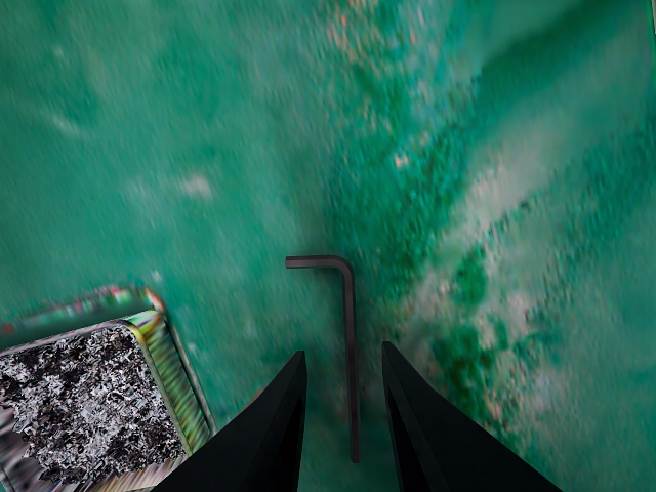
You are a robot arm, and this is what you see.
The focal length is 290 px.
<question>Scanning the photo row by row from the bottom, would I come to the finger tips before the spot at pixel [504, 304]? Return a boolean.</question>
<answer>True.</answer>
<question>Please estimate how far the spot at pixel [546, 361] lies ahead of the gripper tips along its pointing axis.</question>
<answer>1.5 cm.</answer>
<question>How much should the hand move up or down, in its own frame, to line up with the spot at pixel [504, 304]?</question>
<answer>Up 1.1 cm.</answer>
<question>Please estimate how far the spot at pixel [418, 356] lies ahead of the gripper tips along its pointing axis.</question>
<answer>1.7 cm.</answer>
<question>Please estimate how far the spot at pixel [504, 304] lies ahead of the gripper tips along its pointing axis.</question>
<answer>2.2 cm.</answer>
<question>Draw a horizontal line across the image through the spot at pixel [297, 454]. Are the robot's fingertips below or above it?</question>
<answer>Above.</answer>
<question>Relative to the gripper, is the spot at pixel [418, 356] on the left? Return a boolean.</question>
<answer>False</answer>
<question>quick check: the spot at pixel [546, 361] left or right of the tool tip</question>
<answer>Right.</answer>
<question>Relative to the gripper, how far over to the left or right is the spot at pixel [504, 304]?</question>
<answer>Right 6.8 cm.</answer>
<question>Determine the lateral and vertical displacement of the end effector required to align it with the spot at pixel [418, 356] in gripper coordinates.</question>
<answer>Right 3.4 cm; down 1.4 cm.</answer>
